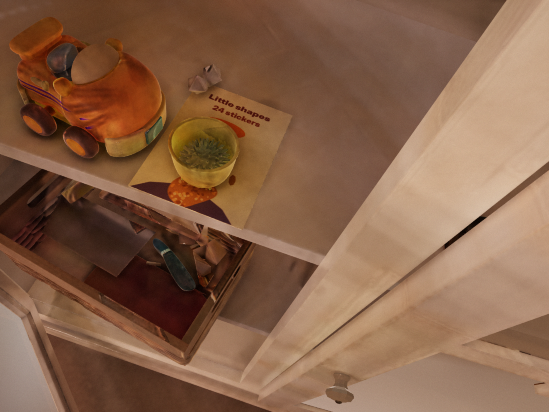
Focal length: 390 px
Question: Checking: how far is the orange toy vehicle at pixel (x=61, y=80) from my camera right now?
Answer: 298 mm

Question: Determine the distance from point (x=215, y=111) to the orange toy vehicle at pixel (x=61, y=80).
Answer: 139 mm

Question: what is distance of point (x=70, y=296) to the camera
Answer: 528 mm

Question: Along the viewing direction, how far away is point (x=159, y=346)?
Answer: 494 mm

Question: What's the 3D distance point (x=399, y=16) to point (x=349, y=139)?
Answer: 257 mm

